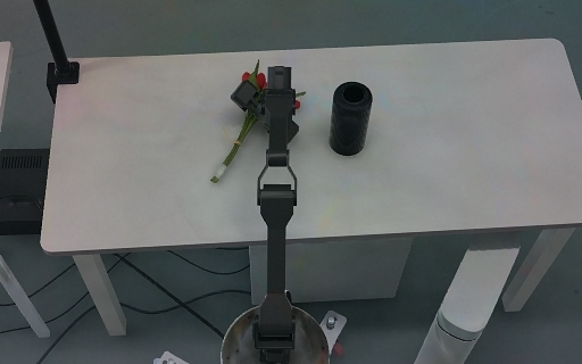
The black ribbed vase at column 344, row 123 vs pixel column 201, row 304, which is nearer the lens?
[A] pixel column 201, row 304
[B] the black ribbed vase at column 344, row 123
B
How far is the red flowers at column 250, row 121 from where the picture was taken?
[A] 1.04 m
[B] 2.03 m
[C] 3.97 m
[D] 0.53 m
B
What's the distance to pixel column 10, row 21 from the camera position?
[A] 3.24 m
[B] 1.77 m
A
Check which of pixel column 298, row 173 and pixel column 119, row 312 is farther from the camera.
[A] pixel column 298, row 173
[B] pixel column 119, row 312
B
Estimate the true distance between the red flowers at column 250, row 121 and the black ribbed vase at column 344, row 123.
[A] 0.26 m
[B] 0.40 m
A
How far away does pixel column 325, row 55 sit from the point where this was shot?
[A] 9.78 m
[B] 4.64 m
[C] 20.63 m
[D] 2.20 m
D
